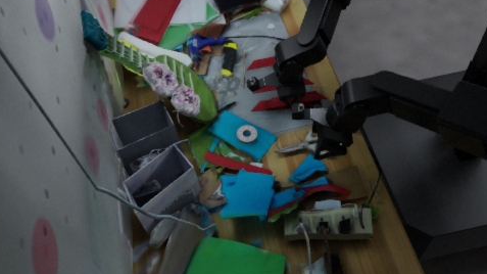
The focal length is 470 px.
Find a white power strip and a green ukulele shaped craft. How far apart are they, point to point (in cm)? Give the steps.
White power strip: pixel (336, 227), depth: about 101.7 cm
Green ukulele shaped craft: pixel (172, 79), depth: about 112.9 cm
Gap across the image: about 49.0 cm
Depth gap = 112.9 - 101.7 = 11.2 cm
Total distance = sqrt(gap across the image^2 + depth gap^2) = sqrt(49.0^2 + 11.2^2) = 50.3 cm
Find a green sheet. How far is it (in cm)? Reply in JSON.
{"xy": [229, 268], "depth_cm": 100.3}
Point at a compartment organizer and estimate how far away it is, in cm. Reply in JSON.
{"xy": [142, 132], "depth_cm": 121.5}
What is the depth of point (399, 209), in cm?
153.6
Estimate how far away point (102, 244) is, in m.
0.863
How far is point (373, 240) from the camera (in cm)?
103.0
